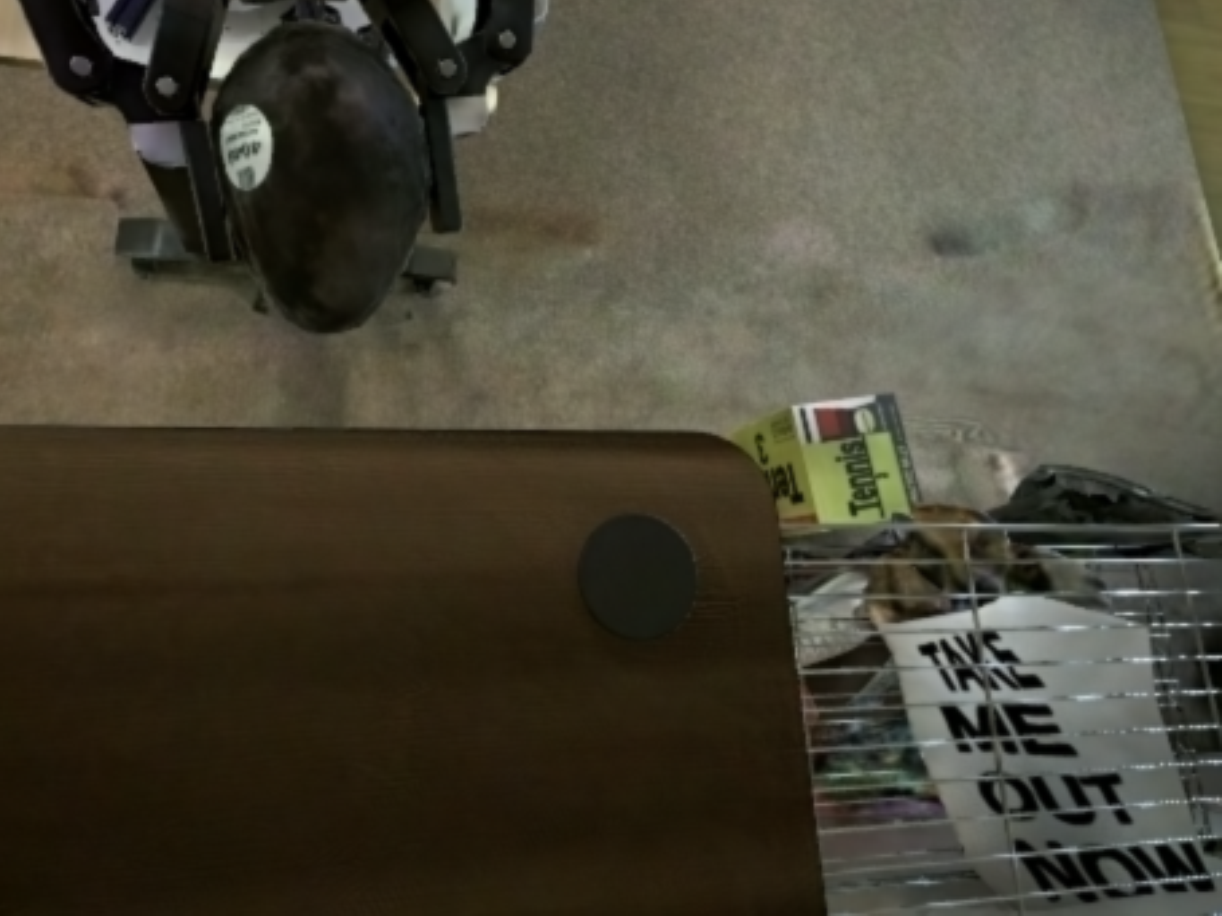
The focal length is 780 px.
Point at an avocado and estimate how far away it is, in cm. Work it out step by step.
Location: (320, 237)
Edges: (292, 22), (360, 327)
Size in pixels = sqrt((360 - 292)^2 + (327 - 22)^2) = 312 px
Physical size ≈ 8.2 cm
Depth = focal length * physical size / size in pixels = 780 * 8.2 / 312 = 20.5 cm
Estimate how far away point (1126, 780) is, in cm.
97.4
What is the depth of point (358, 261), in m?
0.213
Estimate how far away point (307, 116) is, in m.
0.198
